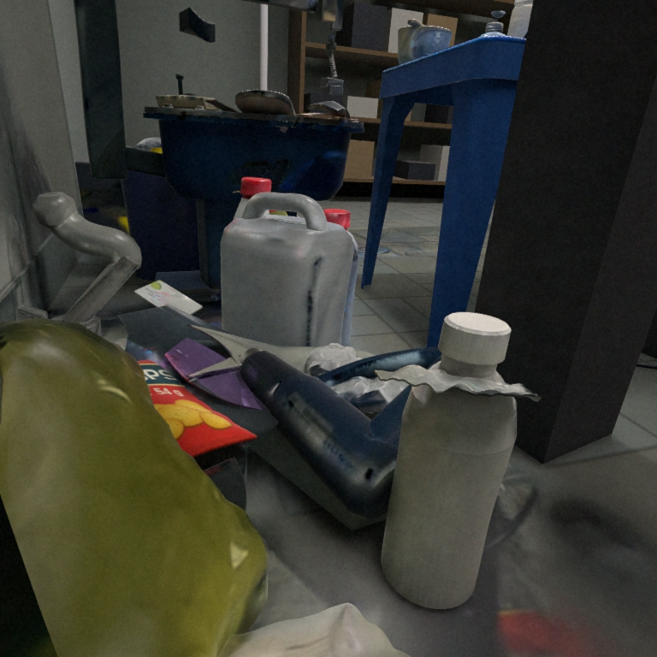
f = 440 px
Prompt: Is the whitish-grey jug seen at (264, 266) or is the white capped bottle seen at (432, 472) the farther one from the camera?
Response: whitish-grey jug

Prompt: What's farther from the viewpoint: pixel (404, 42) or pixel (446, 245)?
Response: pixel (404, 42)

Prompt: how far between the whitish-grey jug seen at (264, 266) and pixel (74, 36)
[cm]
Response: 152.6

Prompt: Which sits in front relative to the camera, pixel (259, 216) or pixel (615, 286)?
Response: pixel (615, 286)

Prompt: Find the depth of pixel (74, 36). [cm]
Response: 152.4

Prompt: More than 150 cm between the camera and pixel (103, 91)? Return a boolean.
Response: False

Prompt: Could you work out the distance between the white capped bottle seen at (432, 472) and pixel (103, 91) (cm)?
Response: 79.6

